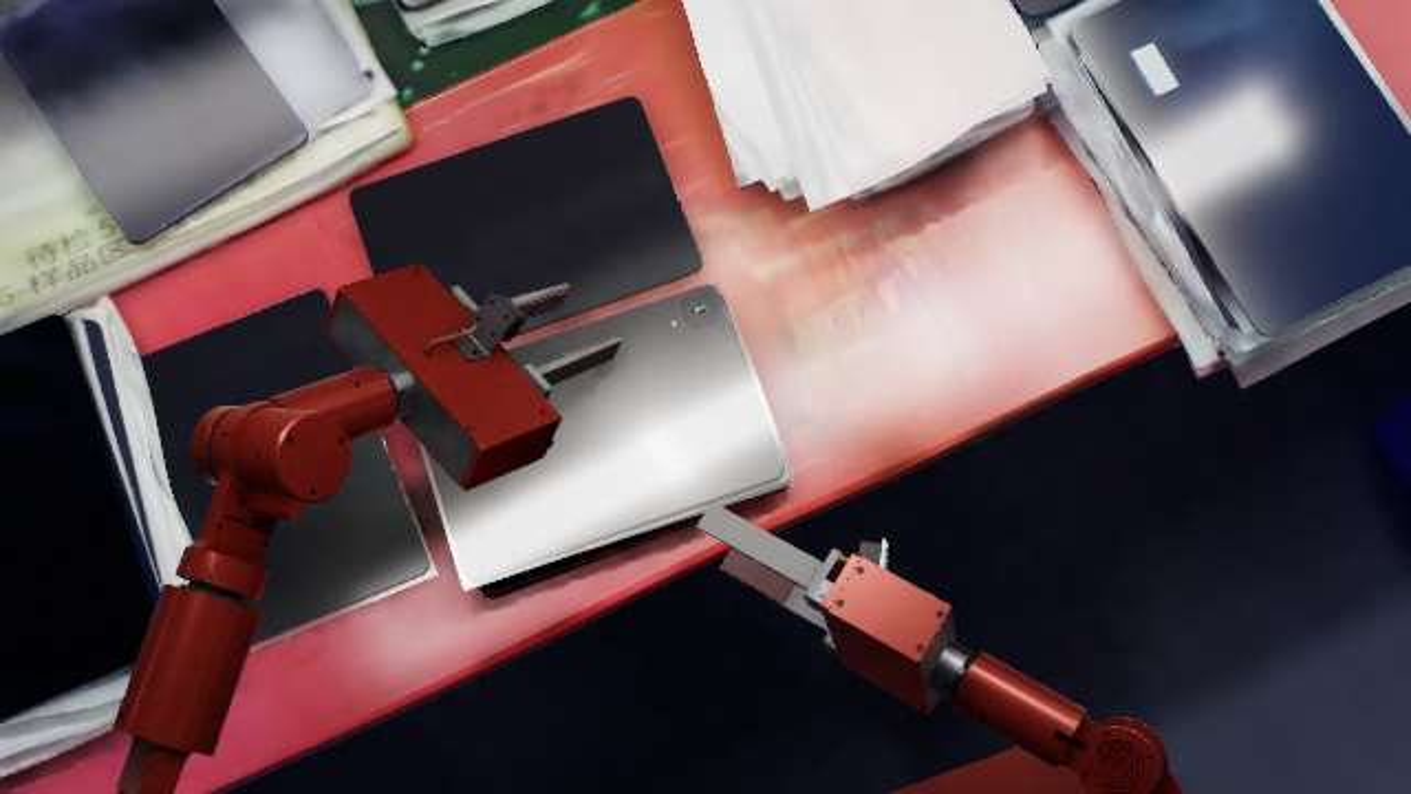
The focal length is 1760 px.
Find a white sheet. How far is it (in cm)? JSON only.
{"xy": [722, 73], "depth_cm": 133.8}
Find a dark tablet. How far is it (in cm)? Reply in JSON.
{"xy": [142, 71], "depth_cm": 140.0}
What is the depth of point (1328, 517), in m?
2.081
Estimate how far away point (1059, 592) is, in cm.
206.0
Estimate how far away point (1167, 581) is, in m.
2.062
